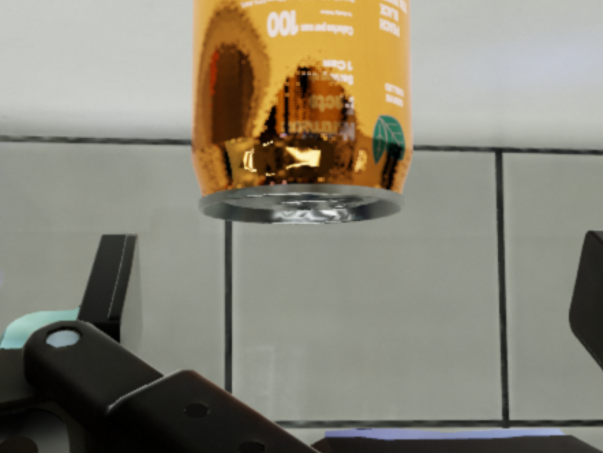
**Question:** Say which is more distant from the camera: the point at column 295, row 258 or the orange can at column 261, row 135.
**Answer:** I think the point at column 295, row 258.

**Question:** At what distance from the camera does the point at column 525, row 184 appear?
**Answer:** Close to 25.0 inches.

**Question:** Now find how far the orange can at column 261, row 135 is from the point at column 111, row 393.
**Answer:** Estimated: 4.1 inches.

